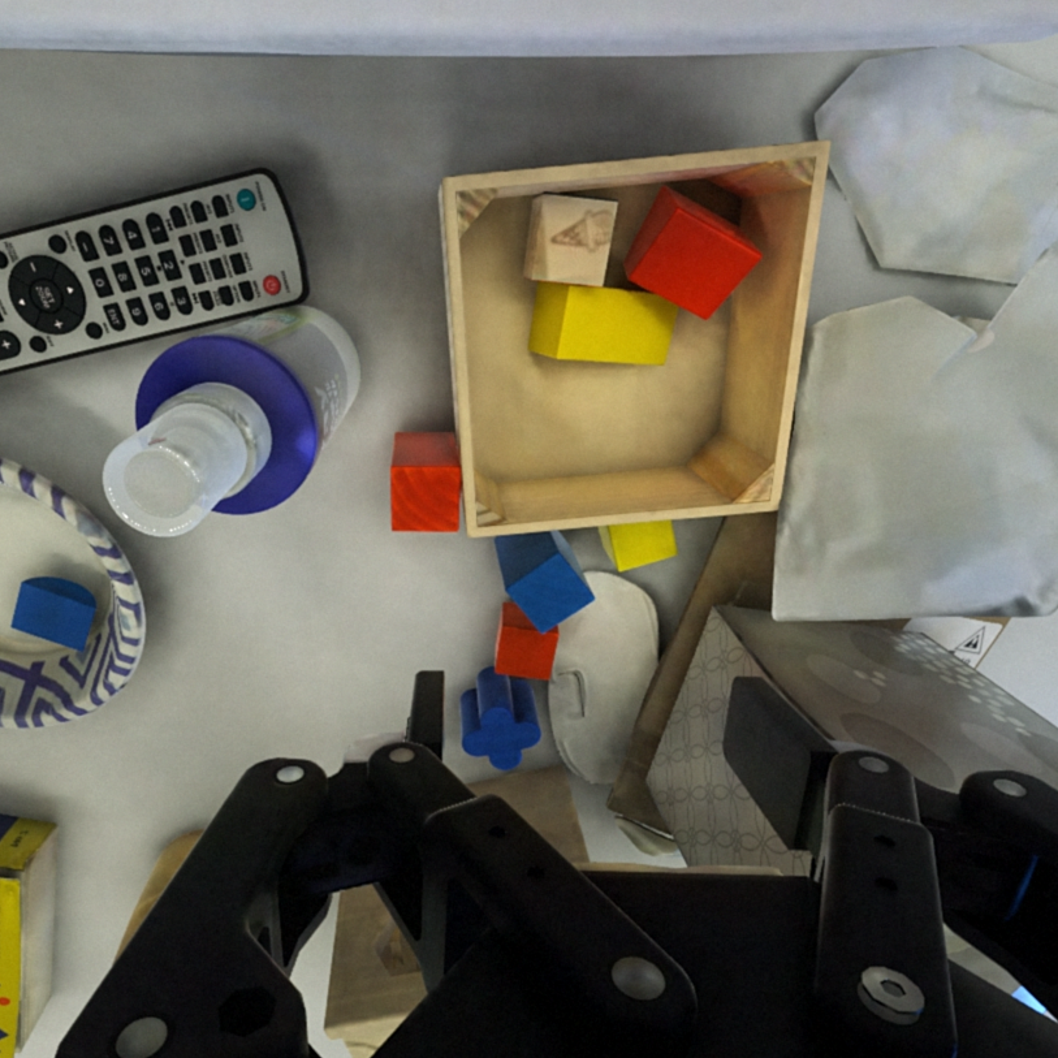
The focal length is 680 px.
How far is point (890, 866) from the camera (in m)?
0.086
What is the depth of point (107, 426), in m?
0.327
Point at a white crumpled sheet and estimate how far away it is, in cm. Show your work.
Position in the image: (905, 555)
Endpoints: (940, 312), (940, 616)
Span in pixels = 616 - 312 = 304 px
Physical span ≈ 11.8 cm
Depth = focal length × physical span / span in pixels = 680 × 11.8 / 304 = 26.4 cm
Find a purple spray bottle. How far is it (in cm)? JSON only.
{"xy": [283, 388], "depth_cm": 18.7}
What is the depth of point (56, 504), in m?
0.303
